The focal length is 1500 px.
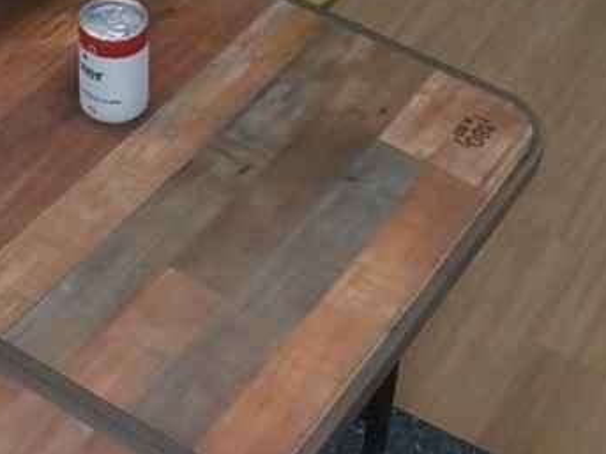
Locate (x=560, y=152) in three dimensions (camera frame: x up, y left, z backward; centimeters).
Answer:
(11.2, -39.0, -226.0)

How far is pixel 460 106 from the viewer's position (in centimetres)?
123.6

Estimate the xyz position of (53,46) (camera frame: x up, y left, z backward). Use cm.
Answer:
(15.0, 20.7, -124.8)

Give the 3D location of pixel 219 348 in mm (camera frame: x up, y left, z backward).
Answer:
(-84, 57, -1040)

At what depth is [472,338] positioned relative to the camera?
199.4 centimetres

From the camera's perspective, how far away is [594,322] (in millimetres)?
2030

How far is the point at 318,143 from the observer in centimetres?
119.1

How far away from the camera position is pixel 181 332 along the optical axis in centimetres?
104.7

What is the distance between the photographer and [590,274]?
2.090 m

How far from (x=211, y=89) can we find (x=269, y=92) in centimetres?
4.8

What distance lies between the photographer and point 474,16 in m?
2.476

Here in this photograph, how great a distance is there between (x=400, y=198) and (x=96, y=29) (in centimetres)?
26.5

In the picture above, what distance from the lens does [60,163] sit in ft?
3.783

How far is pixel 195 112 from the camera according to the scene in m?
1.205
